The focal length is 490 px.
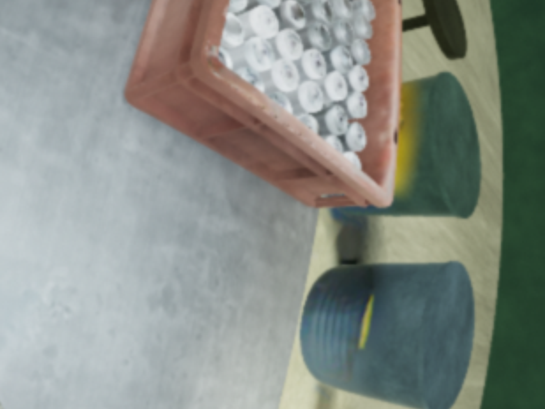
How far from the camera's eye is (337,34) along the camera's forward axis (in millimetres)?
584

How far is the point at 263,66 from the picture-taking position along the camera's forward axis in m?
0.460

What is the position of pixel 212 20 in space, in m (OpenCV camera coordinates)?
(-0.041, -0.145, 0.368)

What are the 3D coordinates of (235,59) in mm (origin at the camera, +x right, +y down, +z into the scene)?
(-31, -140, 464)

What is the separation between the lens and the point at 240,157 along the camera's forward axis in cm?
52.9

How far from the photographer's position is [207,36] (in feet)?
1.191

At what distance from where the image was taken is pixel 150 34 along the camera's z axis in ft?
1.477

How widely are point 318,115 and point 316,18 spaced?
117 mm

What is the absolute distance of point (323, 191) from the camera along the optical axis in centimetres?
60.3

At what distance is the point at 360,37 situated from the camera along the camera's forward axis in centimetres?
63.8

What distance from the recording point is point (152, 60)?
444 millimetres

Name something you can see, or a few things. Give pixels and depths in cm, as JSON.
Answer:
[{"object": "faded red crate", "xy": [223, 118], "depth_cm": 46.6}]
